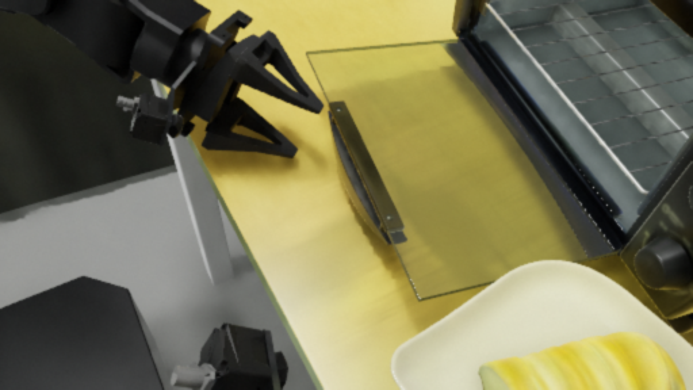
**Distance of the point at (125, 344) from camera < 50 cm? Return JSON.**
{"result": false}

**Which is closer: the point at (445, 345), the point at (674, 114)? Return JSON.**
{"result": "point at (445, 345)"}

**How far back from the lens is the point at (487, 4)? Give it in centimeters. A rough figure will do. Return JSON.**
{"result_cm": 55}

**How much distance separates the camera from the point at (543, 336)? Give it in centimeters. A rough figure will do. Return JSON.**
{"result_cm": 32}

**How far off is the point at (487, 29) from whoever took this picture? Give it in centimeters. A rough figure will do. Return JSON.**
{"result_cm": 60}

